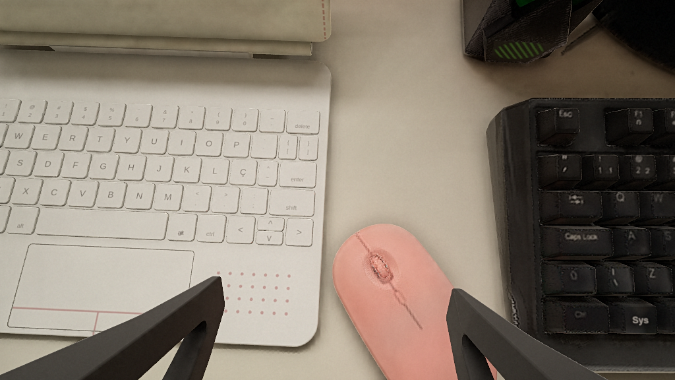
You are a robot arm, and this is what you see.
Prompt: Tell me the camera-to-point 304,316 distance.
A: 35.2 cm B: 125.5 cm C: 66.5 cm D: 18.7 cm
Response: D: 18.7 cm

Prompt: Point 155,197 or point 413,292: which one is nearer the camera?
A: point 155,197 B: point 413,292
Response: B: point 413,292

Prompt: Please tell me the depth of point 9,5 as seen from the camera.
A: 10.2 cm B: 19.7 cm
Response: B: 19.7 cm

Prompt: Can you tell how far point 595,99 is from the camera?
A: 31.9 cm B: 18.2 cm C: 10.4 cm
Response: B: 18.2 cm

